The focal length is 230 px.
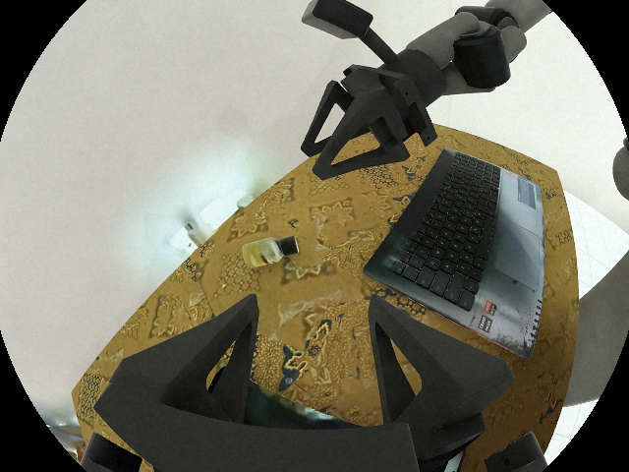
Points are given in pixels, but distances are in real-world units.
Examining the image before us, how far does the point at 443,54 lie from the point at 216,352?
0.800 feet

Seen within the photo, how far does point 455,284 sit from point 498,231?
4.95 inches

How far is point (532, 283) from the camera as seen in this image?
0.187 metres

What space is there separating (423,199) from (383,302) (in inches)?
10.70

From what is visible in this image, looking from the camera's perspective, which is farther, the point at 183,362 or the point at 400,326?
the point at 400,326

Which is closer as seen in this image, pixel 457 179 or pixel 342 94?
pixel 342 94

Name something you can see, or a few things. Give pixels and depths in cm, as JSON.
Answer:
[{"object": "keyboard assembly", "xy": [489, 241], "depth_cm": 24.1}, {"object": "small bottle", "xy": [263, 257], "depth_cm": 27.1}]

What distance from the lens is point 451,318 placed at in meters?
0.195

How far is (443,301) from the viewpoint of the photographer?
209mm

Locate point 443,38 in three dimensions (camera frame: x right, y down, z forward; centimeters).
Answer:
(10.6, -16.2, 11.3)

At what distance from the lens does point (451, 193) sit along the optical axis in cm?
31.2

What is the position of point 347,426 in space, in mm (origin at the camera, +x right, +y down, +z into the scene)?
(27, 159, 141)

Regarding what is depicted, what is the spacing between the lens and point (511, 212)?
0.264 metres

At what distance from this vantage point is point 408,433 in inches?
1.13

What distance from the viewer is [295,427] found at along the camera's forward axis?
0.145 m

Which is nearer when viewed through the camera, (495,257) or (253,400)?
(253,400)

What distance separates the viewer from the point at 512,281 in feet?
0.650

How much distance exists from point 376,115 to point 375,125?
0.049 feet
